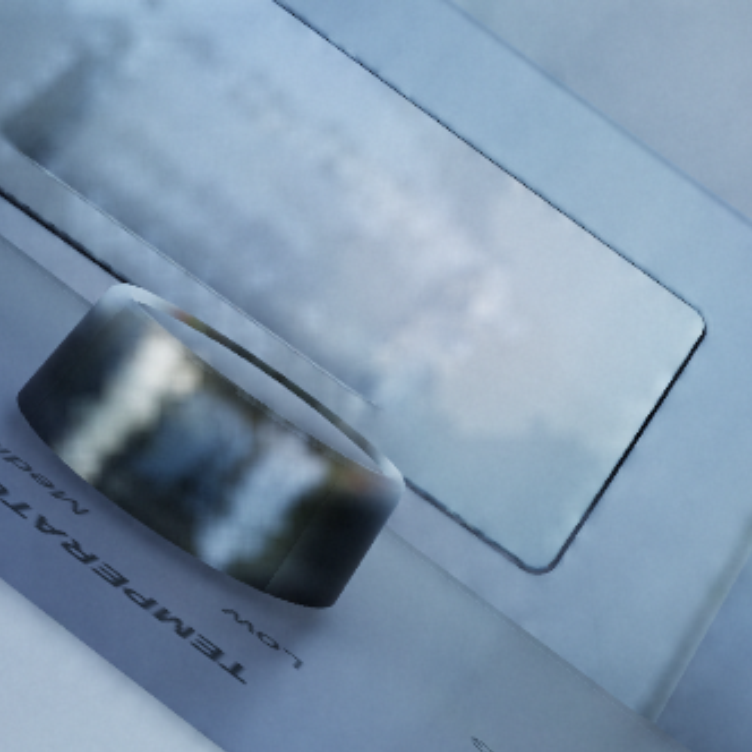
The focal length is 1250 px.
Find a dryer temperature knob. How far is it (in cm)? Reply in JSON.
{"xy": [166, 374], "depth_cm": 15.0}
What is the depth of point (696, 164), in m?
0.364
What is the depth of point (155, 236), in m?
0.314
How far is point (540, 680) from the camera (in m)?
0.235
